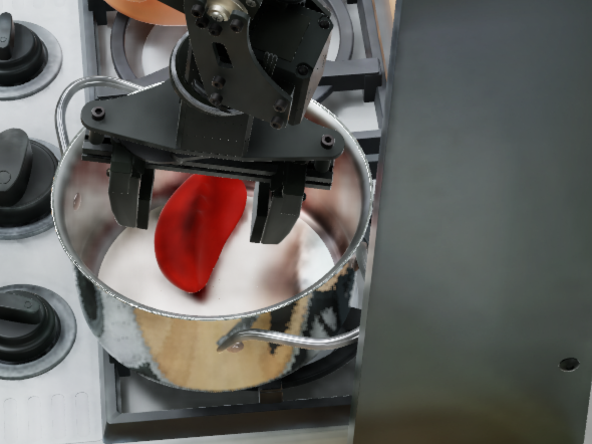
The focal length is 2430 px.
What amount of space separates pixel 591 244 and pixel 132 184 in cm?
19.1

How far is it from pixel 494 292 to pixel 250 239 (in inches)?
5.50

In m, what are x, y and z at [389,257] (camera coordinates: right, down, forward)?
(0.033, 0.013, 0.868)

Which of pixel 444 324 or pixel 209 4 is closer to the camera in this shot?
pixel 209 4

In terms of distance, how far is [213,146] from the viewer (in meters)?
0.94

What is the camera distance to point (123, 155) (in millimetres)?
950

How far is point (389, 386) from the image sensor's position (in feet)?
3.04

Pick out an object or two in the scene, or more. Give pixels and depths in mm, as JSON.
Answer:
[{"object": "red vegetable", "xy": [210, 204], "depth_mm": 1029}, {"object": "knob", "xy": [5, 175], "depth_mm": 1054}]

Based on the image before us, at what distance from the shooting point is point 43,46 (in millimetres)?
1133

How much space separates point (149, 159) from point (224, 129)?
1.53 inches

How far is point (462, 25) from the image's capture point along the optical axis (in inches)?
30.75

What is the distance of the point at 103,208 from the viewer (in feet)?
3.36

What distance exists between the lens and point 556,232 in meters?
0.87

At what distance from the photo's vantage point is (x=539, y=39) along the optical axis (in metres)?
0.79

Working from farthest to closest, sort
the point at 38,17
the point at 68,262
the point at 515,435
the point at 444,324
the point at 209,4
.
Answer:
the point at 38,17 > the point at 68,262 > the point at 515,435 > the point at 444,324 > the point at 209,4

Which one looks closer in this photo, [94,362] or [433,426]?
[433,426]

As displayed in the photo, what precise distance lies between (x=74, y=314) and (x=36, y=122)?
0.11 metres

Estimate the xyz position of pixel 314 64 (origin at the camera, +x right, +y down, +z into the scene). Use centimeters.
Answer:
(0.7, -5.6, 87.0)
